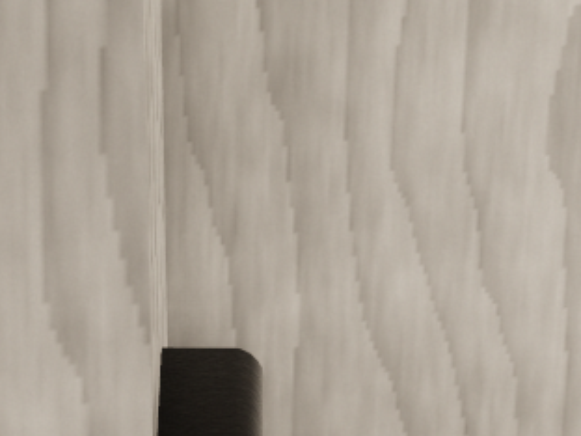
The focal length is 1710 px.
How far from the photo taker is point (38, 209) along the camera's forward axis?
0.271 feet

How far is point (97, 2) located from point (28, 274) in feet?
0.046

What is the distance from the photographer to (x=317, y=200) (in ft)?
0.408

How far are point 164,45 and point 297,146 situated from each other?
1.2 cm

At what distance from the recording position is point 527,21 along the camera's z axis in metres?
0.121

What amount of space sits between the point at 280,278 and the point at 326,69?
0.63 inches

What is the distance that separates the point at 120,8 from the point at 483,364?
5.8cm

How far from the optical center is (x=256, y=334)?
0.418 feet

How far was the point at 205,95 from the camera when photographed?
0.121 meters

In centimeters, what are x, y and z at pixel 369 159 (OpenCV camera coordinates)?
(0.6, -0.4, 12.4)

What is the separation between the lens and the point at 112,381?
86mm

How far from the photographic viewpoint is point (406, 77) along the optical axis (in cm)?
12.2

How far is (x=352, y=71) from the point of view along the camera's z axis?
12.1cm

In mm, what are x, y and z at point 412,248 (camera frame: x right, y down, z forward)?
(9, 2, 126)

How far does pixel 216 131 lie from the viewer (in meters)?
0.122

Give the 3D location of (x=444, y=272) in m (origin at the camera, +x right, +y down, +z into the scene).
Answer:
(0.011, 0.004, 0.127)
